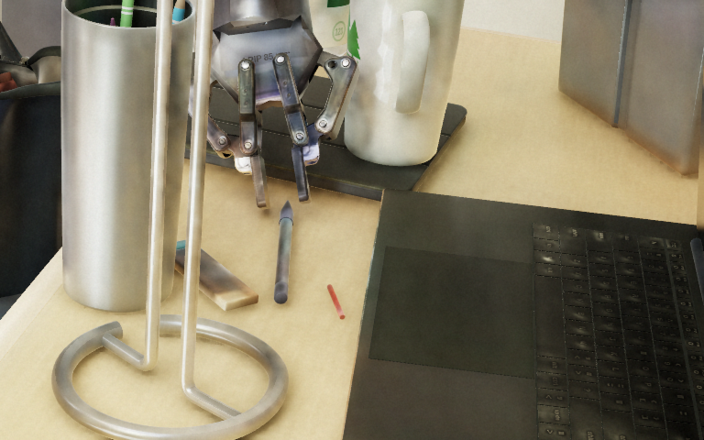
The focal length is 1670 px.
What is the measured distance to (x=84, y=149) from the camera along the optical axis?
1.002m

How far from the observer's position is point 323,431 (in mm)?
952

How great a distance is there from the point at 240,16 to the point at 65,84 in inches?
8.40

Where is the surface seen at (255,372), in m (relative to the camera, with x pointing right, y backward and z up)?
(-0.058, -1.002, -0.091)

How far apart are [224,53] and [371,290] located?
0.231 m

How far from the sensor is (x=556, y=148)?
1.361m

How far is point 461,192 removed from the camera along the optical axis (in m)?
1.264

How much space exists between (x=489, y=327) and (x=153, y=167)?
0.253m

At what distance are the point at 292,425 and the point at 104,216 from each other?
17.9cm

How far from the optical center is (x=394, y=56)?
3.993 ft

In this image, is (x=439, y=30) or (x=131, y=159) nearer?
(x=131, y=159)

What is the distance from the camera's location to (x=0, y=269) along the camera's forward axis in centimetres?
116.6

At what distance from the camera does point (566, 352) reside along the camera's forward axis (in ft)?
3.376

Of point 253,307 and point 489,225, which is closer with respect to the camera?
point 253,307

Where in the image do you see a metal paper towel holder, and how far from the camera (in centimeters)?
[158,321], 96.6 centimeters

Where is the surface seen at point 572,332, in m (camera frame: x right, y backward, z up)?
(0.139, -1.052, -0.071)

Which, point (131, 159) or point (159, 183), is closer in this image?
point (159, 183)

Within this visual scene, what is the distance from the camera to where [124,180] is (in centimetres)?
100.6

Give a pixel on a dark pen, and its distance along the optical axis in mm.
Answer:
[284, 240], 1142 mm
